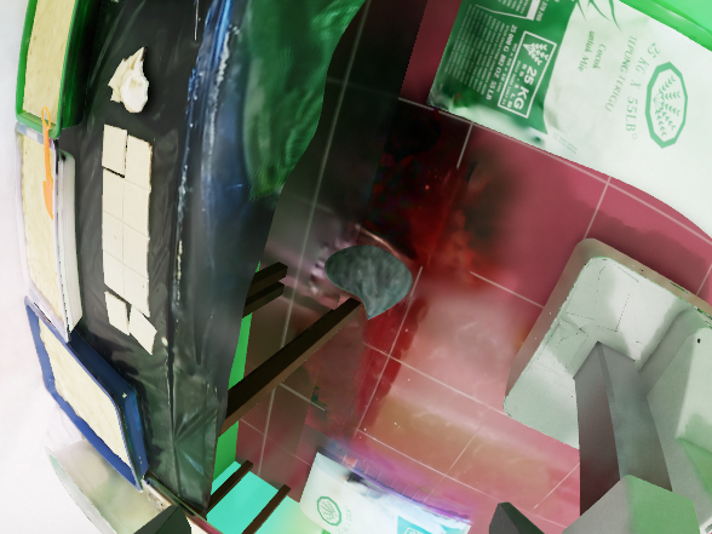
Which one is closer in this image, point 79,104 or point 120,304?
point 79,104

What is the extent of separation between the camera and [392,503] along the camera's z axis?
1.441 m

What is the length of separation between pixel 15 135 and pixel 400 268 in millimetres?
1060

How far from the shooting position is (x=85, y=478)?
1.764ft

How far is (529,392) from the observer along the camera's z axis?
0.902 metres

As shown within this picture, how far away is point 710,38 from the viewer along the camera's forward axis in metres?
0.552

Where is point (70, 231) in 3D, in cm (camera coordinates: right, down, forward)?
(-41.0, -5.2, 45.5)

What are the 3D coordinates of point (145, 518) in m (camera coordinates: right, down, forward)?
(-0.434, 0.517, 0.602)

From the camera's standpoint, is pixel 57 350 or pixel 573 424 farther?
pixel 573 424

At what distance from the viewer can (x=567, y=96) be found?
70.3 cm

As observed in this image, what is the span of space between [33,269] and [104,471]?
41.4 cm

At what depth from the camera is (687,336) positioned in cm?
60.5

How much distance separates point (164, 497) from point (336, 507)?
3.857 feet

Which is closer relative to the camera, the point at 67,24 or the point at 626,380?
the point at 67,24

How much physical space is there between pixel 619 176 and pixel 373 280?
787 mm

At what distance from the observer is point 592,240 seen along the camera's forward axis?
0.879 metres

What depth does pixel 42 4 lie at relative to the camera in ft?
1.151
